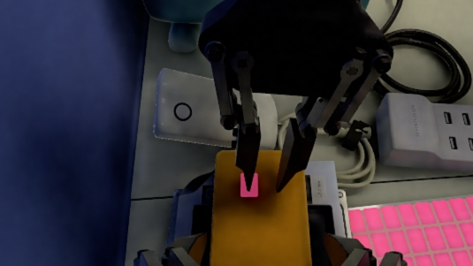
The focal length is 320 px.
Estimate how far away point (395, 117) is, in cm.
28.2
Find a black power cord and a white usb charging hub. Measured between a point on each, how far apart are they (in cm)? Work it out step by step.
Black power cord: pixel (425, 40), depth ≈ 35.8 cm
White usb charging hub: pixel (409, 125), depth ≈ 27.7 cm
Offset in the image plane ≈ 11.9 cm
Depth offset = 35.8 - 27.7 = 8.1 cm
Total distance = √(offset in the image plane² + depth offset²) = √(11.9² + 8.1²) = 14.4 cm
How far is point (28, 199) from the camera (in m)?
0.17
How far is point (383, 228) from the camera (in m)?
0.27
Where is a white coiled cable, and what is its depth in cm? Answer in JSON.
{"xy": [359, 133], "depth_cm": 29.4}
